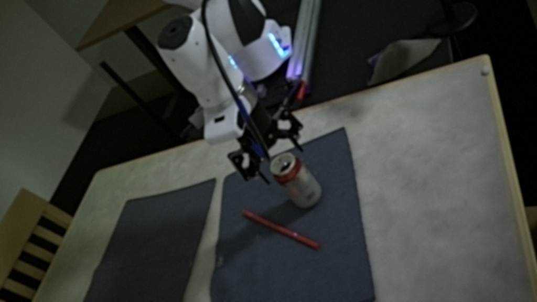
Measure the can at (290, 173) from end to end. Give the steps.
True size ≈ 12.5 cm
Endpoints: (277, 156), (314, 204)
Apparent size = √((314 - 277)² + (204 - 156)²) = 61 px
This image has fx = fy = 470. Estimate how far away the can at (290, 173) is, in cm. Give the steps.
Distance from the camera = focal length × true size / apparent size = 470 × 12.5 / 61 = 96.3 cm
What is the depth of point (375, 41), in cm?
127.1
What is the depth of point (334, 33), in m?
1.402
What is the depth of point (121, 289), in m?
1.108
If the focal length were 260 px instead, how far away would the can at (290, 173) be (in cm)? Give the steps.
Distance from the camera = focal length × true size / apparent size = 260 × 12.5 / 61 = 53.3 cm
